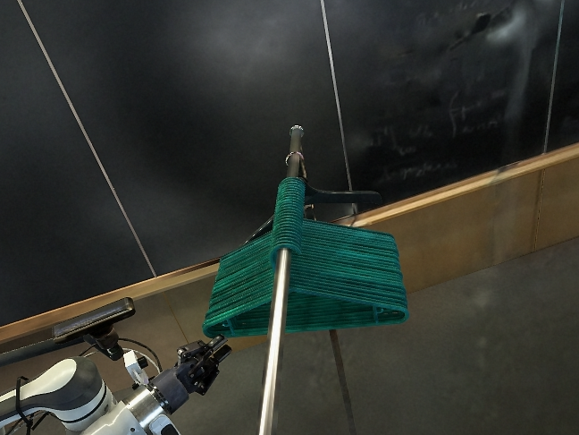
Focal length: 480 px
How much distance separates the camera from the black hanger seen at [313, 197]?
a. 2.426 m
b. 1.187 m
=> b
How far away does the green hanger seen at [376, 322] sit from the point where this was shot?
a. 0.942 m
b. 1.411 m
=> a
Does the metal clothing rack seen at [271, 378] appear closer to the camera than the spot at pixel [64, 421] in this picture?
a. Yes
b. No
=> a
the spot at pixel [127, 364] further from lens than the spot at pixel [384, 235]
a. No
b. Yes
=> a
